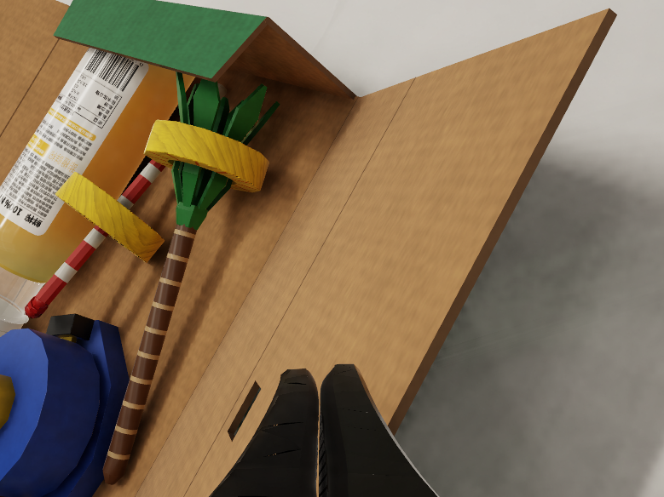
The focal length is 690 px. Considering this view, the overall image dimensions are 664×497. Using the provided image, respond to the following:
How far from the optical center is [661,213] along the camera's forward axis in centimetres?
21.1

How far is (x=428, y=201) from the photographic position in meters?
0.180

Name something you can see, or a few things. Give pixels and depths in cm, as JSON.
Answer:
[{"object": "straw", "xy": [48, 291], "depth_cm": 31.4}, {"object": "blue round toy", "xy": [48, 406], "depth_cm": 28.4}, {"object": "ring", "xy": [197, 140], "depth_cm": 28.2}, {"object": "palm tree", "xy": [210, 185], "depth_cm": 29.8}]

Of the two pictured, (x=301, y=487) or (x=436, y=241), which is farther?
(x=436, y=241)

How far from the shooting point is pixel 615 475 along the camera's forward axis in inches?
7.51

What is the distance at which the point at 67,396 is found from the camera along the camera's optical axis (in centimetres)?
29.2

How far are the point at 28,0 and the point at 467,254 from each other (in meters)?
0.407

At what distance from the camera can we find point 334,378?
115mm

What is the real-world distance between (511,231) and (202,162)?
12.7cm

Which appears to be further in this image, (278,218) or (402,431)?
(278,218)

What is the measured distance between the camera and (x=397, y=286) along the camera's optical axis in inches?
6.70

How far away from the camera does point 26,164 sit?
35.2 centimetres

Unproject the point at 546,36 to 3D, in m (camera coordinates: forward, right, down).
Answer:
(0.168, 0.053, -0.052)

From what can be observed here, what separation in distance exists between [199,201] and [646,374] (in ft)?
0.634

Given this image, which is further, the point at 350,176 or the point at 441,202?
the point at 350,176

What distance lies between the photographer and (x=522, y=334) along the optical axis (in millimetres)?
222

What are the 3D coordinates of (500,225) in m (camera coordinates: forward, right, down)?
(0.144, 0.036, -0.005)

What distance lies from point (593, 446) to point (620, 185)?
84mm
